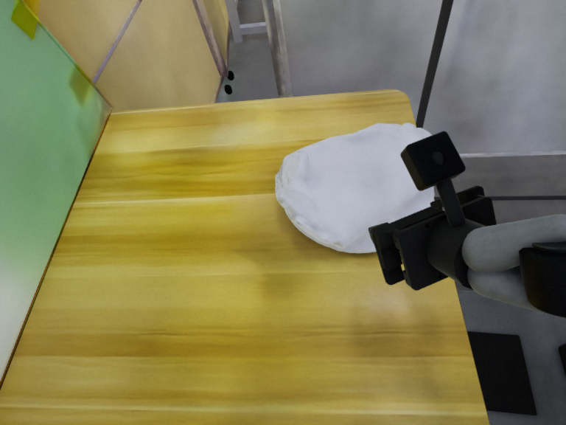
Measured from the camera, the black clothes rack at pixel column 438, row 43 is 73 centimeters away.
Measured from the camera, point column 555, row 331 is 104 centimeters away.
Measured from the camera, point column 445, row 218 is 36 centimeters away.
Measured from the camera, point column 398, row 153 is 64 centimeters away.
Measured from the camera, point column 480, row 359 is 102 centimeters away.
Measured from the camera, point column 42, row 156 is 73 centimeters away.
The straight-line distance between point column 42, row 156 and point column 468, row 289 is 133 centimeters.
